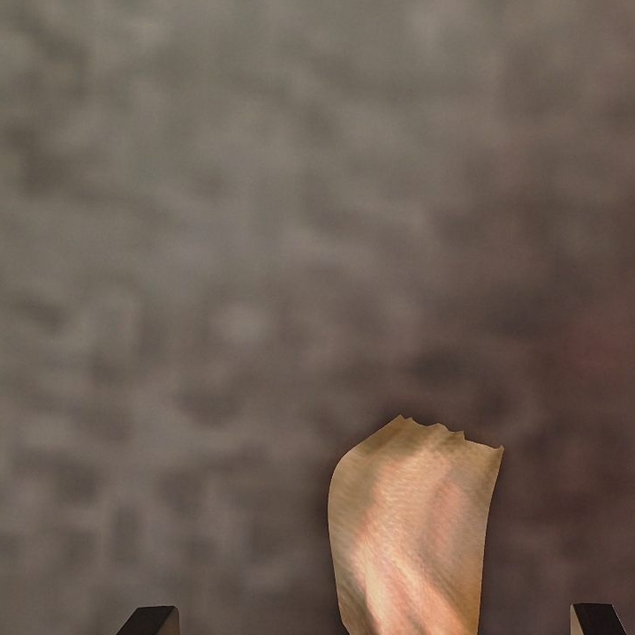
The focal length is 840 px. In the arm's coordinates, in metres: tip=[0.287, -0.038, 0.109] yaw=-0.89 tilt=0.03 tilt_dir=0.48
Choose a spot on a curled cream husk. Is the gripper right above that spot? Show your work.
Curled cream husk: at (389, 570)
Where the gripper would land: (387, 565)
Offset right in the picture ≈ 0.000 m
Offset up in the picture ≈ -0.001 m
Picture right, in the arm's axes = (cos(yaw), sin(yaw)) = (cos(-0.89), sin(-0.89)) = (0.629, -0.777)
Picture up, in the arm's axes = (-sin(yaw), cos(yaw)) = (0.777, 0.629)
Move = offset right · picture right + offset up · picture up = 0.000 · (0.629, -0.777) + (-0.001) · (0.777, 0.629) = (-0.001, -0.001) m
Target = tip + move = (0.287, -0.038) + (-0.001, -0.001) = (0.286, -0.039) m
Length of the move = √((-0.001)² + (-0.001)²) = 0.001 m
Lined up (within 0.02 m)? 0.001 < 0.02, so yes
